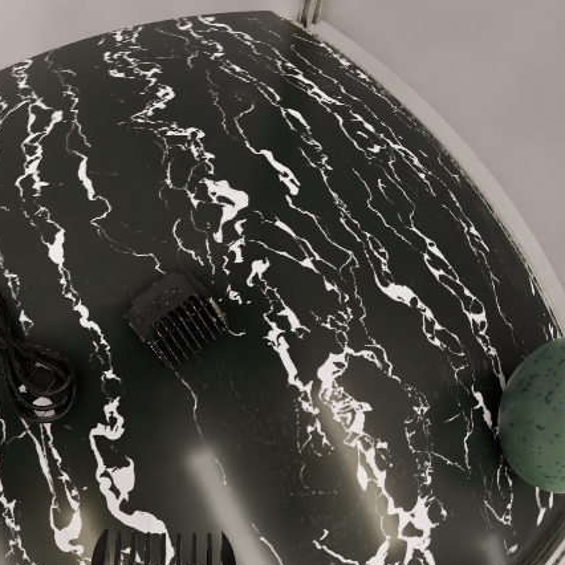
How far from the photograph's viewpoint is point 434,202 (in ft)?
1.016

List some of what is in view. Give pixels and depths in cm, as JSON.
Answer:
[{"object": "green ceramic cup", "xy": [552, 440], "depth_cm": 16.0}]

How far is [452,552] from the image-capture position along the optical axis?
176 mm

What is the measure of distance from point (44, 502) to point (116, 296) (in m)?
0.133

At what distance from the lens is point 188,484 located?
16.2 cm

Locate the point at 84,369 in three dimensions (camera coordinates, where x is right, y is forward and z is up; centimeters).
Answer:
(-11.3, 17.5, -4.8)

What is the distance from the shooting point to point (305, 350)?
0.699 ft

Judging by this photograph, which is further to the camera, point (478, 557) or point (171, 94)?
point (171, 94)

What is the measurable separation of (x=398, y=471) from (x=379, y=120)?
331 mm

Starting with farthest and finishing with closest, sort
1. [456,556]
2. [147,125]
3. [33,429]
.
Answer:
[147,125]
[456,556]
[33,429]

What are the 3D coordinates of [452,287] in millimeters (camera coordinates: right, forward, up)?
(139, 269, 2)

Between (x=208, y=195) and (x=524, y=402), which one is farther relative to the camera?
(x=208, y=195)

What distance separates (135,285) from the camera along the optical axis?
0.206 metres

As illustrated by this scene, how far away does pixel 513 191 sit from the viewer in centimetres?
38.4

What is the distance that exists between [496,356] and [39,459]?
1.093 ft

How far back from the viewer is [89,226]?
0.219 metres

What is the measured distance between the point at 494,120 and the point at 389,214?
253mm

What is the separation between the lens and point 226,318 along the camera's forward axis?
20.3 cm
